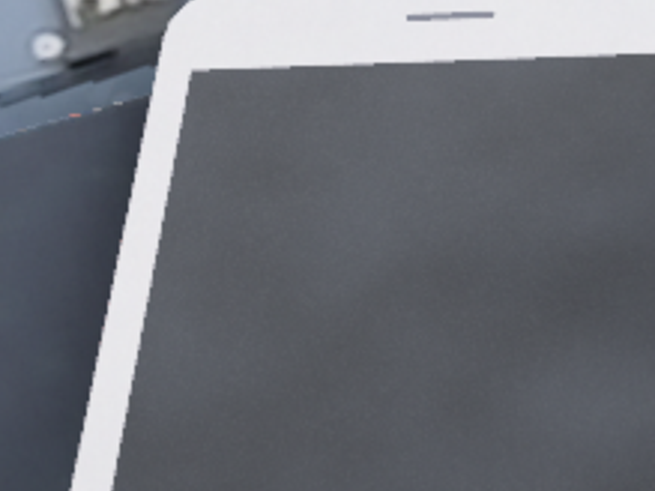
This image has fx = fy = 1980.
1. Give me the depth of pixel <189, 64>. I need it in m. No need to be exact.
It's 0.27 metres away.
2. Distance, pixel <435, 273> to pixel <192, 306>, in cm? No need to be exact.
Roughly 3 centimetres in a straight line.
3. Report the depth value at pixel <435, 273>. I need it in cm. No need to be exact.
Around 24 centimetres.
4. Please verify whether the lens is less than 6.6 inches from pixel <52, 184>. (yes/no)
no
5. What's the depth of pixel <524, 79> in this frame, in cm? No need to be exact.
I'd estimate 26 centimetres.
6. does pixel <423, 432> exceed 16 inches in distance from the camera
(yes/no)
no
